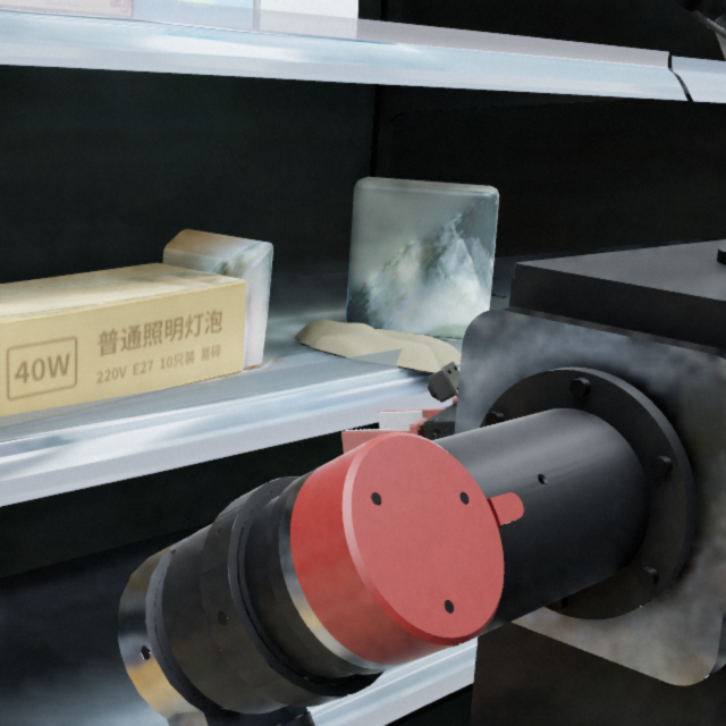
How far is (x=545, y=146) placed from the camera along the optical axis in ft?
7.38

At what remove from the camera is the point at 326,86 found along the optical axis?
184.3cm

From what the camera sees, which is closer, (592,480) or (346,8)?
(592,480)

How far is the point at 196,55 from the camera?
1052 millimetres

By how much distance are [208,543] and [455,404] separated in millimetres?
640

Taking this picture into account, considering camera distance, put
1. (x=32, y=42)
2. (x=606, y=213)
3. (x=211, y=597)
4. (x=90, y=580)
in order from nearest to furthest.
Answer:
(x=211, y=597)
(x=32, y=42)
(x=90, y=580)
(x=606, y=213)

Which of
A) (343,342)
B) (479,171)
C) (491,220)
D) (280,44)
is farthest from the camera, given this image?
(479,171)

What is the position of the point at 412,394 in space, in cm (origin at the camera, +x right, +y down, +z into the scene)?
(4.9, 3.1, 133.7)

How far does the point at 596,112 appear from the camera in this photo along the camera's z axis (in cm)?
234.2

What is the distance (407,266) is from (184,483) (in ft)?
1.63

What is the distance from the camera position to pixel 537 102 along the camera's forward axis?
1743mm

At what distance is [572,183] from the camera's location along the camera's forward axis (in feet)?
7.65

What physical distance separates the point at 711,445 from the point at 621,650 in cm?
11.2

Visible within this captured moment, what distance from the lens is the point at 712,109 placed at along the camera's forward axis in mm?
2642

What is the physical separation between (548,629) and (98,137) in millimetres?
1088

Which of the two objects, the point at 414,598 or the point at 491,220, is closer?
the point at 414,598

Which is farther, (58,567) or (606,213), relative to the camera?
(606,213)

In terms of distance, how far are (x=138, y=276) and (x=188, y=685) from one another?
2.560 feet

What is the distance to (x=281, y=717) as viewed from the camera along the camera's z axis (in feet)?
1.71

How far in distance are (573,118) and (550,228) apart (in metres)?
0.19

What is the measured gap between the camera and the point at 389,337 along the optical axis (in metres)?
1.37

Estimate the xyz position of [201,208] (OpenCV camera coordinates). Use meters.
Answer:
(-0.208, -0.199, 1.722)

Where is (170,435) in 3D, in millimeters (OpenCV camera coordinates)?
(-160, 60, 1116)
